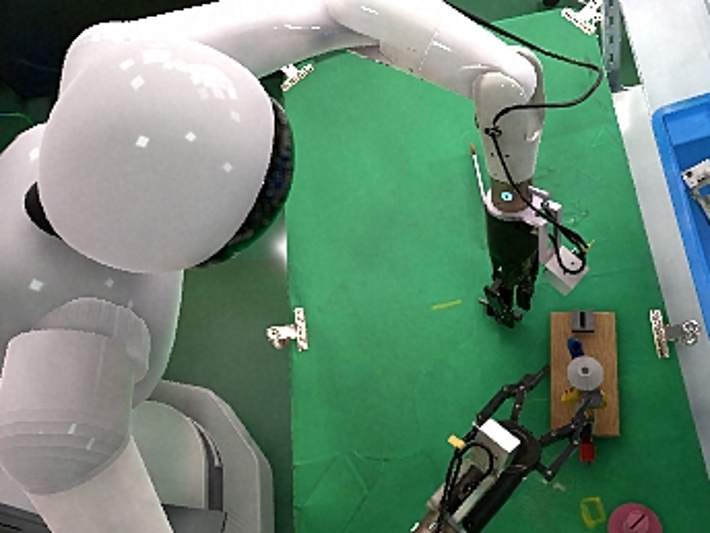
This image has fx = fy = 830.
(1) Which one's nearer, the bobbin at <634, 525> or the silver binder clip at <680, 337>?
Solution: The bobbin.
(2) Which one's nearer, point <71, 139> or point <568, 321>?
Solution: Point <71, 139>.
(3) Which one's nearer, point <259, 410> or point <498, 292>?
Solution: Point <498, 292>.
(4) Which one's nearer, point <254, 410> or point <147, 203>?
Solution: Point <147, 203>.
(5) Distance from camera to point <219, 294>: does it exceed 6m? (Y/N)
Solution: N.
